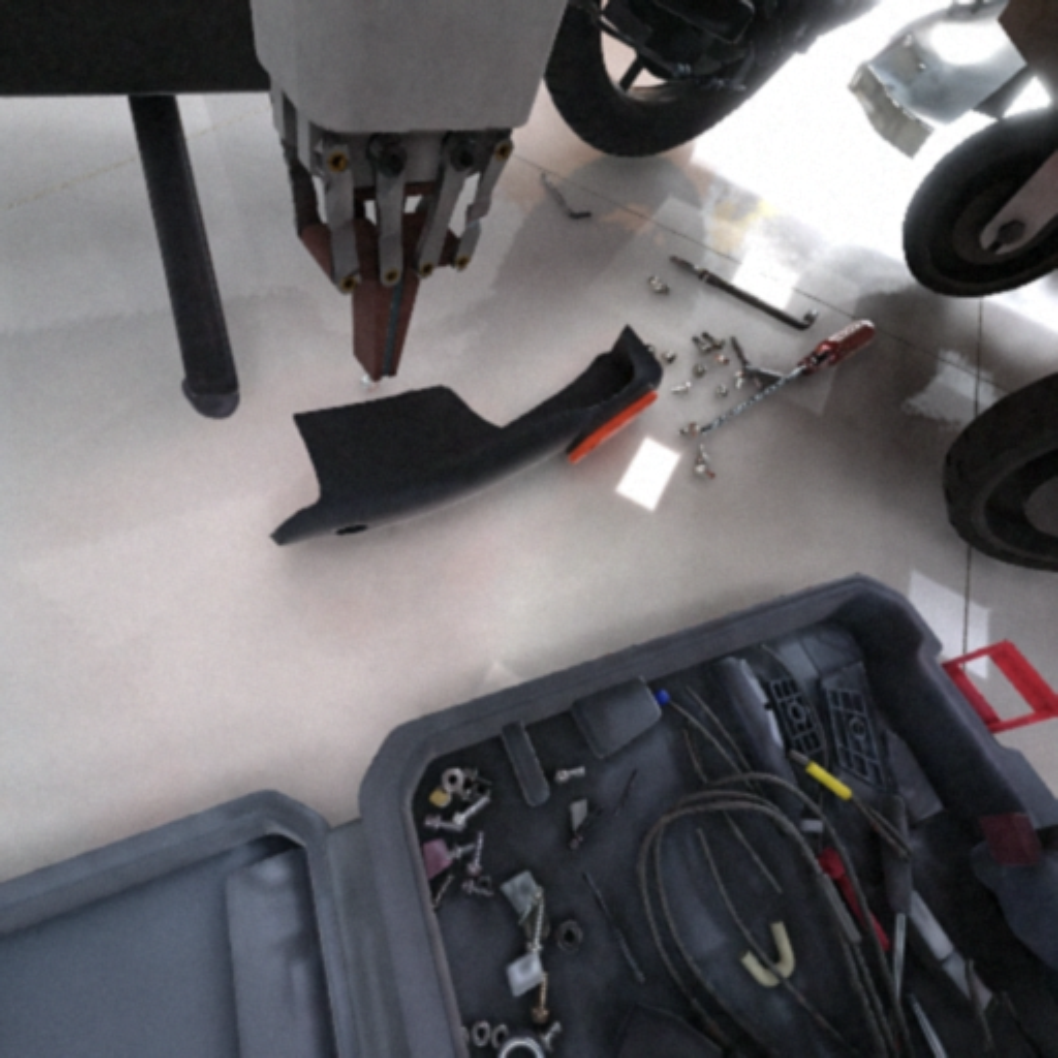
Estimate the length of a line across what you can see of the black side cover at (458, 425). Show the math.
Actual size ≈ 6.8 cm
Opposite edges: (448, 386), (477, 494)
Apparent size = √((477 - 448)² + (494 - 386)²) = 112 px
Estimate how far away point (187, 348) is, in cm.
33.4
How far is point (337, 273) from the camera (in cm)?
18.9
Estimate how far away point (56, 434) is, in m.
0.323
